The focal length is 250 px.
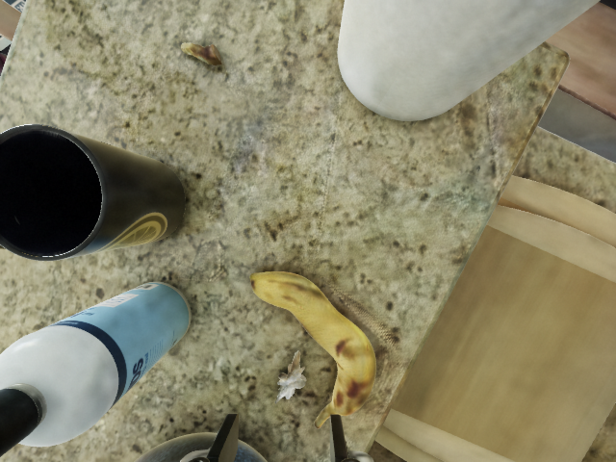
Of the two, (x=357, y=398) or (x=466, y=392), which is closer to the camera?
(x=357, y=398)

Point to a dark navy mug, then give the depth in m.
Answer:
(60, 196), 0.204 m

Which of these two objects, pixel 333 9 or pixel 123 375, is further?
pixel 333 9

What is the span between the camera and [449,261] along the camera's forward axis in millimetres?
252

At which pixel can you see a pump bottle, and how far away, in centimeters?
[77, 354], 14.1 centimeters

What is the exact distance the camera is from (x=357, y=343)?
228mm

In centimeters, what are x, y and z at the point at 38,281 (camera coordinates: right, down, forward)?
(-27.7, 5.2, 25.8)

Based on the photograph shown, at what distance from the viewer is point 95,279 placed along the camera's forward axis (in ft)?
0.844

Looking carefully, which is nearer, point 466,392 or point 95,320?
point 95,320

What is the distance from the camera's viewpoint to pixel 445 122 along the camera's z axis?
24.2 centimetres

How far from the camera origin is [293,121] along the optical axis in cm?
24.3

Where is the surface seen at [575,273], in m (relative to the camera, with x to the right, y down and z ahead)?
(0.355, 0.057, 0.333)

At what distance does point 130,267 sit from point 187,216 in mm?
80

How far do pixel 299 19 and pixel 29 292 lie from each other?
15.13 inches

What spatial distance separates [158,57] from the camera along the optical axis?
0.239 metres

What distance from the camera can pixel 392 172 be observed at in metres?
0.246

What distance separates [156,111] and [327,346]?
27.7 cm

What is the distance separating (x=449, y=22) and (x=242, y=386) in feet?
1.087

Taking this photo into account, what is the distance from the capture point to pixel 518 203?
34.2 cm
